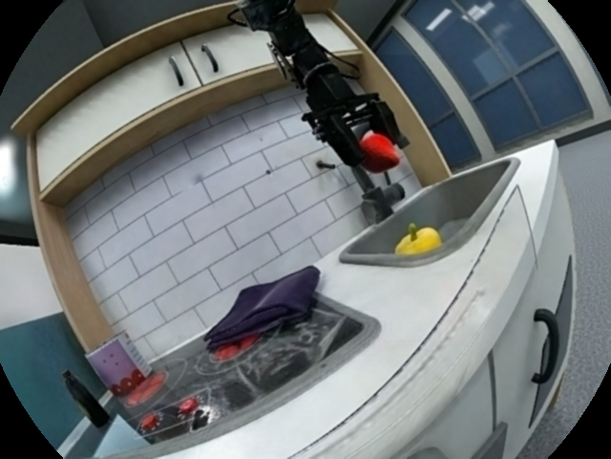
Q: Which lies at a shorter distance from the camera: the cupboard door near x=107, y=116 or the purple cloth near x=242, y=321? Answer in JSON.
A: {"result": "purple cloth"}
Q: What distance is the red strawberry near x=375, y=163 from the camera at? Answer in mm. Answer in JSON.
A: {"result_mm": 199}
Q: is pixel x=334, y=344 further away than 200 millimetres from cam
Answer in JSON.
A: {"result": false}
